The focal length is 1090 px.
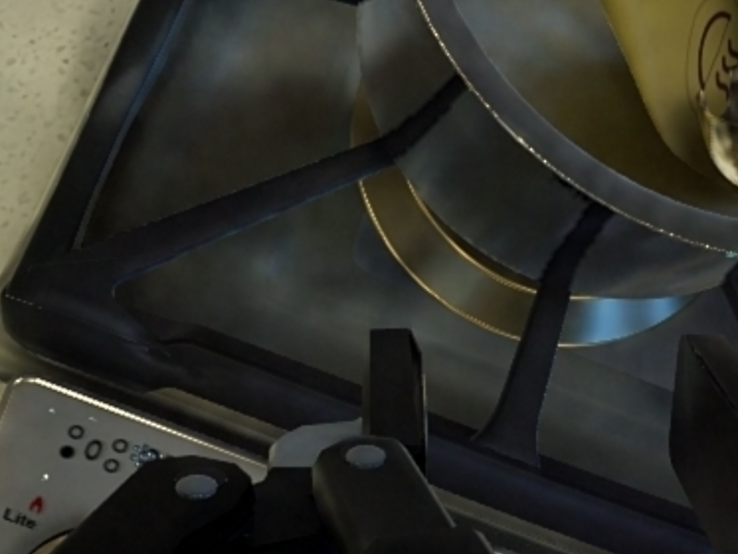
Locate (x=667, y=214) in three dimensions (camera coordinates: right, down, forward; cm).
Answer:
(6.0, -1.3, 21.9)

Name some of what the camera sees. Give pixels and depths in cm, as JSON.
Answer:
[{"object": "gas stove", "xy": [84, 317], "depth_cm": 29.6}]

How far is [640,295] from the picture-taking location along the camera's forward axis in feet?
0.991

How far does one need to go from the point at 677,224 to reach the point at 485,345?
17.8 centimetres

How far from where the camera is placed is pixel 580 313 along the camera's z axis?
1.283 ft

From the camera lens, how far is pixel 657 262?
0.262 m

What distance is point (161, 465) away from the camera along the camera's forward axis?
0.123m

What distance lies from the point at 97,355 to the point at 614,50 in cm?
17.7

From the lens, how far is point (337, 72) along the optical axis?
1.293 ft

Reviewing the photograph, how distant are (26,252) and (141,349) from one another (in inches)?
1.64

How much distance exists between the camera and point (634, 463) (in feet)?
1.233

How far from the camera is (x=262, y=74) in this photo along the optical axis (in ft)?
1.187

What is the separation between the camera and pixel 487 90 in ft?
0.713

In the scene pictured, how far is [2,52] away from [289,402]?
0.154 m

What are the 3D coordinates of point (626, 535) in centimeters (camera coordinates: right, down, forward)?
(7.2, 7.2, 31.4)
